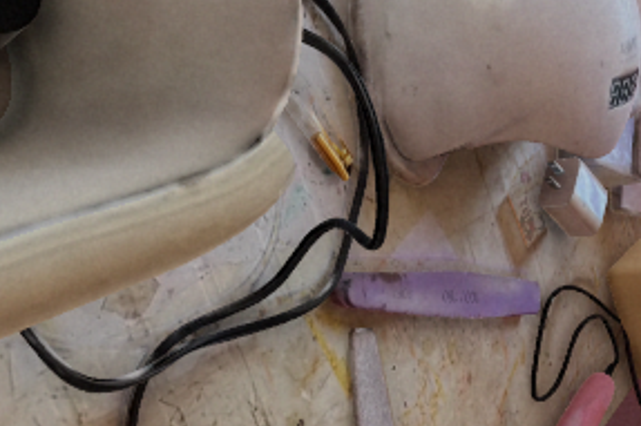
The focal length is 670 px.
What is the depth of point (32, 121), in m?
0.23
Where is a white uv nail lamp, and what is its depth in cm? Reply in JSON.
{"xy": [461, 27], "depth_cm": 32.8}
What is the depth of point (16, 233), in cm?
10.5
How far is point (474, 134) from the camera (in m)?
0.34
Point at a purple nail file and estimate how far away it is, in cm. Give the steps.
Position in the image: (476, 299)
Endpoints: (434, 316), (436, 270)
Size in the image = sqrt((436 - 434)^2 + (316 - 270)^2) = 46 px
Actual size ≈ 2.5 cm
Depth = focal length * actual size / size in the image = 670 * 2.5 / 46 = 36.4 cm
